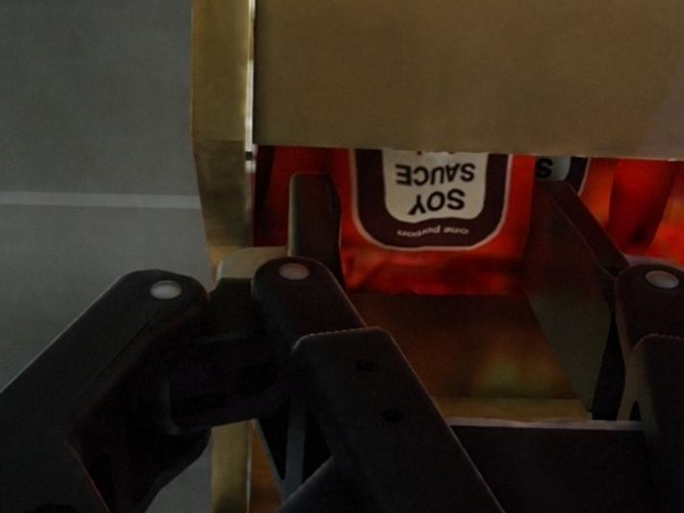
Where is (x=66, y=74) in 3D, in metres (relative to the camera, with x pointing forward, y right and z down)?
(0.324, -0.104, -0.069)

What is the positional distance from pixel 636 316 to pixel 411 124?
4.0 cm

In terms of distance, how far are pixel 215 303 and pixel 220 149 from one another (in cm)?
2.3

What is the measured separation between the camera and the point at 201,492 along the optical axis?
0.35 metres

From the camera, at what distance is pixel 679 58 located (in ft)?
0.41

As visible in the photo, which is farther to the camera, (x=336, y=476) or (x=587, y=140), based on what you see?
(x=587, y=140)

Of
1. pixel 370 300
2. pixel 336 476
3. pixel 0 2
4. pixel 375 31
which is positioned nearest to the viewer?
pixel 336 476

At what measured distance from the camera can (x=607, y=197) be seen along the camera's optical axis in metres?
0.18

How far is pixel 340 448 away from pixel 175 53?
26.5 centimetres

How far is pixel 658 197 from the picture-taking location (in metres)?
0.19

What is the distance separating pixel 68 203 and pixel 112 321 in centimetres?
23.3

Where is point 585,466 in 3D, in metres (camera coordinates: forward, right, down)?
(0.098, 0.026, 0.023)

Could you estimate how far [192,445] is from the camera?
0.13 metres

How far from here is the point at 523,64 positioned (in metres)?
0.12

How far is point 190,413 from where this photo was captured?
124 millimetres

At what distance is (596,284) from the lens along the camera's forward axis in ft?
0.45

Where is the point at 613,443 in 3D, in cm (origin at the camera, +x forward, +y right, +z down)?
(10.2, 3.0, 2.1)

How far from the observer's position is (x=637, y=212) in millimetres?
192

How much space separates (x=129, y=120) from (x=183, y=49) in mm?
34

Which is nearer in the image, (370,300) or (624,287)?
(624,287)

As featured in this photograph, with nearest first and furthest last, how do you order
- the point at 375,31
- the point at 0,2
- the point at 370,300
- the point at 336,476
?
the point at 336,476, the point at 375,31, the point at 370,300, the point at 0,2

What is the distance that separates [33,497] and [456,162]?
102 mm
